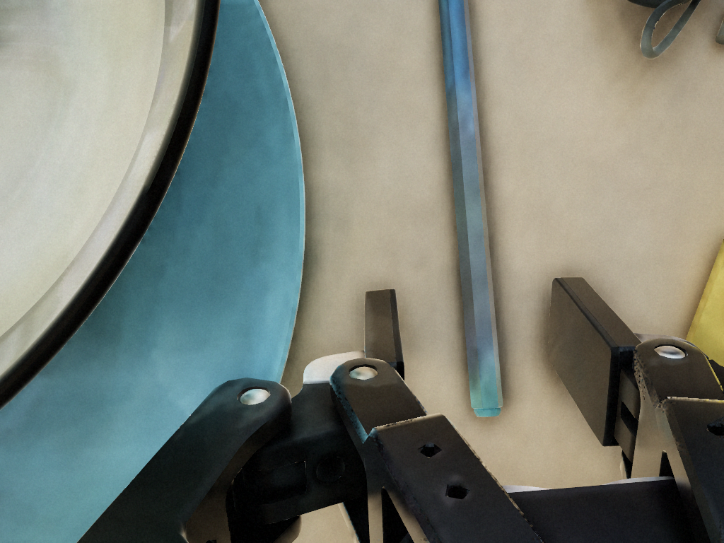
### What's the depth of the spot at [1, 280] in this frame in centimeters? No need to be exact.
around 15 cm

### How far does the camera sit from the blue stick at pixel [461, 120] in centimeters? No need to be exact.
around 18 cm

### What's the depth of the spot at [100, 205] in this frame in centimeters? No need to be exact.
around 14 cm

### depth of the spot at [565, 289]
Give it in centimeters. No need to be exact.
around 16 cm

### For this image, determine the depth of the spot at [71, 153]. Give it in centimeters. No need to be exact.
around 16 cm

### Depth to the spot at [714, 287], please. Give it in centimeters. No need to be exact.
around 18 cm

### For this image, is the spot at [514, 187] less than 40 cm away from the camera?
yes

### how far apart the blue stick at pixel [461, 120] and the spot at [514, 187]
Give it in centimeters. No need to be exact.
around 2 cm

